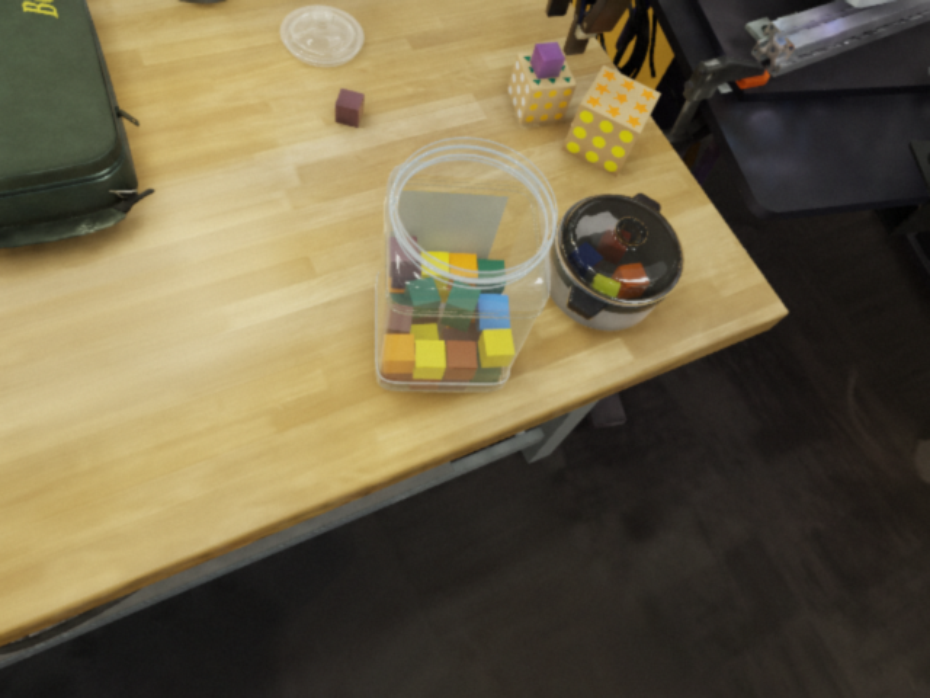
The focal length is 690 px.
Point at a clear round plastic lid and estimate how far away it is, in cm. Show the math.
Position in the image: (310, 38)
Edges: (280, 35), (364, 35)
Span in the image = 364 - 280 = 84 px
Real span ≈ 9.3 cm
Distance from the camera = focal length · real span / span in the image = 690 · 9.3 / 84 = 76.4 cm
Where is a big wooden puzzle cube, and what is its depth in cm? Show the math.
Position in the image: (605, 101)
Edges: (579, 106), (639, 135)
Span in the image = √((639 - 579)² + (135 - 106)²) = 67 px
Real span ≈ 6.9 cm
Distance from the camera = focal length · real span / span in the image = 690 · 6.9 / 67 = 71.1 cm
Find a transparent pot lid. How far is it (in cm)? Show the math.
Position in the image: (611, 263)
Edges: (574, 203), (666, 295)
Span in the image = √((666 - 574)² + (295 - 203)²) = 130 px
Real span ≈ 12.2 cm
Distance from the camera = focal length · real span / span in the image = 690 · 12.2 / 130 = 64.8 cm
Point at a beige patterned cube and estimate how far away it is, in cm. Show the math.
Position in the image: (544, 101)
Edges: (508, 84), (570, 100)
Span in the image = √((570 - 508)² + (100 - 84)²) = 64 px
Real span ≈ 7.5 cm
Distance from the camera = focal length · real span / span in the image = 690 · 7.5 / 64 = 80.9 cm
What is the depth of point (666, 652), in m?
1.270
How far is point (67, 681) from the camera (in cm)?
109.9
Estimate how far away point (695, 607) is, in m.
1.316
